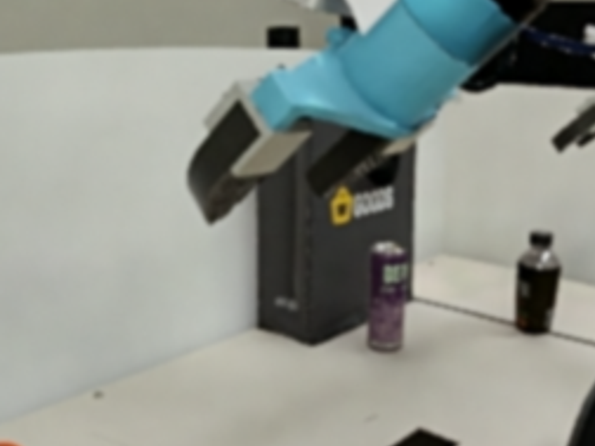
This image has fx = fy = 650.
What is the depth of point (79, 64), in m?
0.747
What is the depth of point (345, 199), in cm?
96.9
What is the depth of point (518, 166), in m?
1.266
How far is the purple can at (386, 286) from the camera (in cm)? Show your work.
Actual size ≈ 16.1 cm
Endpoints: (385, 353), (388, 243)
Apparent size = √((388 - 385)² + (353 - 243)²) = 110 px
Depth = focal length × actual size / apparent size = 650 × 16.1 / 110 = 95.1 cm
